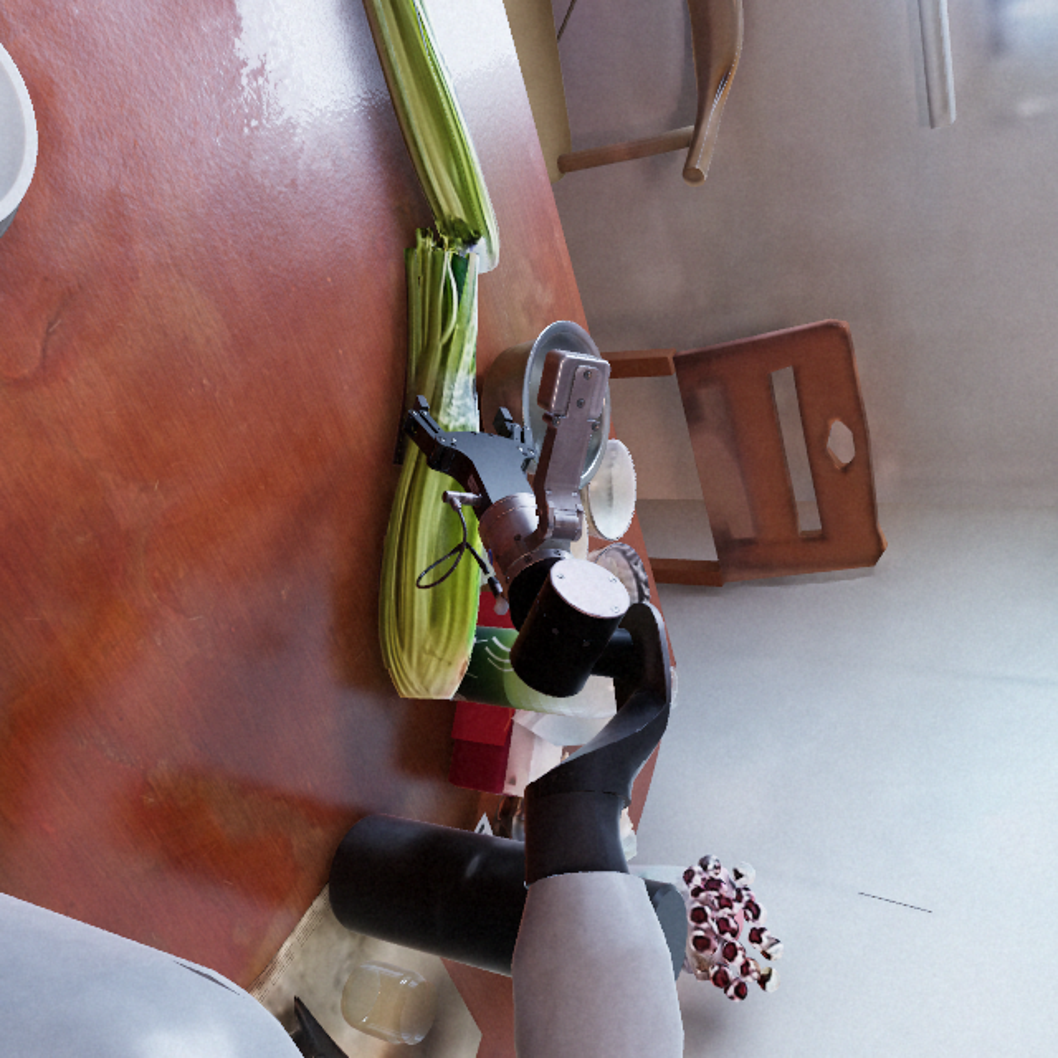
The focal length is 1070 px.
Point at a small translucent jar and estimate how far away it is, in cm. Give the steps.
Position in the image: (384, 1000)
Opposite edges: (344, 987), (434, 1017)
Span in the image = √((434 − 344)² + (1017 − 987)²) = 95 px
Real span ≈ 8.2 cm
Depth = focal length × real span ÷ span in the image = 1070 × 8.2 ÷ 95 = 92.4 cm
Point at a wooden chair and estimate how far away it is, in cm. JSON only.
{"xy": [764, 496], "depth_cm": 181.5}
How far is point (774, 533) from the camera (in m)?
1.849
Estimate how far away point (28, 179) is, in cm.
53.8
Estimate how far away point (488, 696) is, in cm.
94.7
